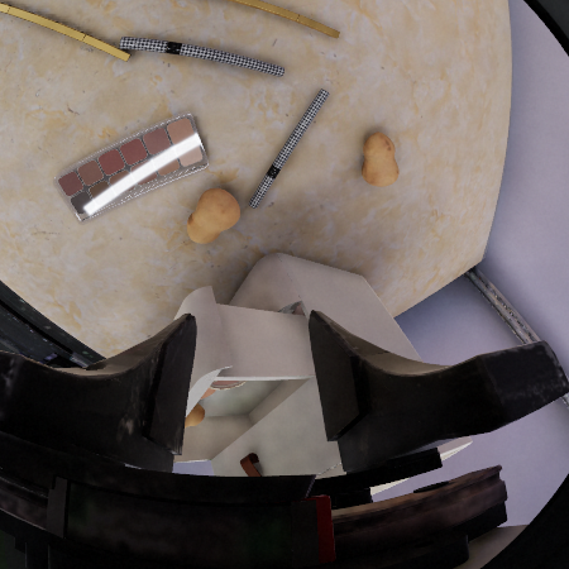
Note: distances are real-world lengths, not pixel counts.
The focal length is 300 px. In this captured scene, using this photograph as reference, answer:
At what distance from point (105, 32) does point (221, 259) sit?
0.253 metres

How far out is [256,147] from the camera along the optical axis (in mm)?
245

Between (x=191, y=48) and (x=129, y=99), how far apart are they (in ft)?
0.203

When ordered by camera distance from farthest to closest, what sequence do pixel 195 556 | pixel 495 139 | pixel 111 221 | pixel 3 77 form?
pixel 495 139
pixel 111 221
pixel 3 77
pixel 195 556

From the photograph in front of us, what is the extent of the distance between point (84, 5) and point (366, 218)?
365 millimetres

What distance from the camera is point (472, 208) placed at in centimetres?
42.8

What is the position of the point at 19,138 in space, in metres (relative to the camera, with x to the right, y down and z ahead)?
(-0.214, -0.115, 0.151)

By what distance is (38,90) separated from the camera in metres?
0.134

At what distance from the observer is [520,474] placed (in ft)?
1.178

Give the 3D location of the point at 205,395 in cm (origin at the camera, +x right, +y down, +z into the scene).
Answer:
(-9.3, 13.4, 33.3)

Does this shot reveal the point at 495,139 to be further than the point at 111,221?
Yes

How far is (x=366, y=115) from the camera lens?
255 mm

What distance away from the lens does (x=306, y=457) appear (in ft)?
0.727

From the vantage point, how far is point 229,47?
174 mm

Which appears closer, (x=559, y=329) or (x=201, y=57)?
(x=201, y=57)

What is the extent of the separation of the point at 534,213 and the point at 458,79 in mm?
282

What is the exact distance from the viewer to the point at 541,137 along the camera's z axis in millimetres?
280
